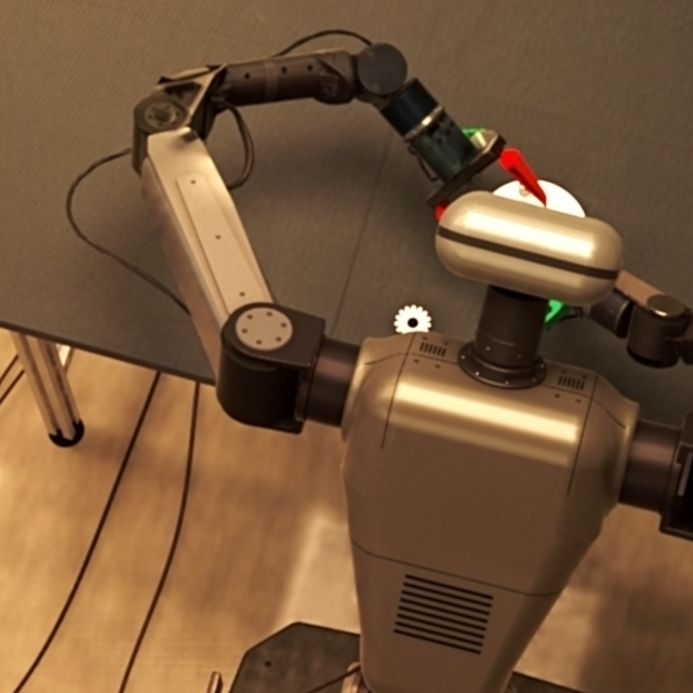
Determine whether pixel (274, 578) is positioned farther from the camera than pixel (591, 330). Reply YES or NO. YES
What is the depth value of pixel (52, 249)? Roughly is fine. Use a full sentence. Along the camera's viewing axis, pixel (52, 249) is 365 cm out.
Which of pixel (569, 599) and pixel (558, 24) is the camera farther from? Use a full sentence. Of pixel (569, 599) and pixel (558, 24), the one sitting further away is pixel (569, 599).
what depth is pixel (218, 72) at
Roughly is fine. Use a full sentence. The range from the camera to pixel (218, 72) is 339 cm.
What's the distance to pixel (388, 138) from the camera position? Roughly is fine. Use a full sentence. The distance between the lens and pixel (388, 138) is 369 cm.
